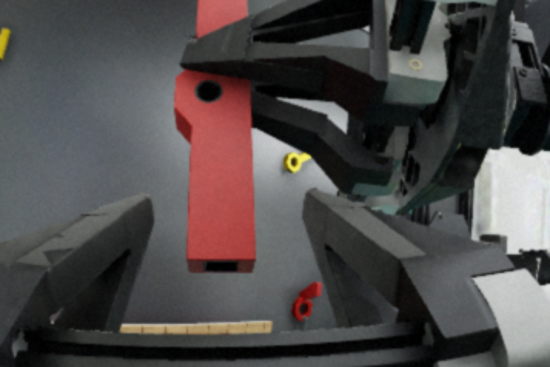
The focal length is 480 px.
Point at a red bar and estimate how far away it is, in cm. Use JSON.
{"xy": [217, 232], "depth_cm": 15.5}
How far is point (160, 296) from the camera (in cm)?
40.8
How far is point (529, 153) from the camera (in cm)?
17.8
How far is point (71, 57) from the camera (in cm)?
37.8
